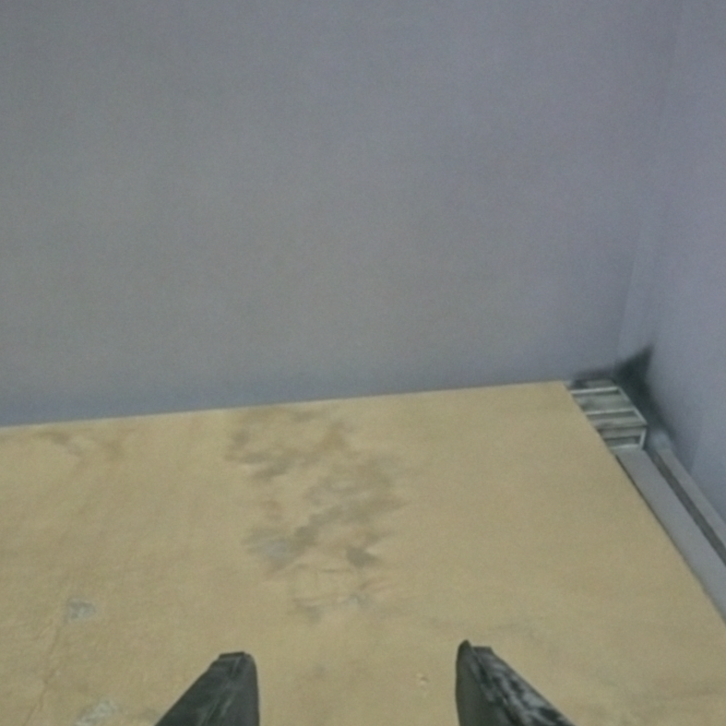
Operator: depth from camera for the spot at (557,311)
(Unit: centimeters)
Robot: 68.6 cm
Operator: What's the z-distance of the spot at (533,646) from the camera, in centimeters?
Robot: 46.5 cm
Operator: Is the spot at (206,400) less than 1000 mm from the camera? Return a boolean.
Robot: True
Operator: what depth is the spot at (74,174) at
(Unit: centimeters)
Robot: 57.2 cm
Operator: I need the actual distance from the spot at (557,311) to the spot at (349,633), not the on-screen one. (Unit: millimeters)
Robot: 318 mm
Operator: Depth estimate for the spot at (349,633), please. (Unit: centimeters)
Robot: 47.0 cm
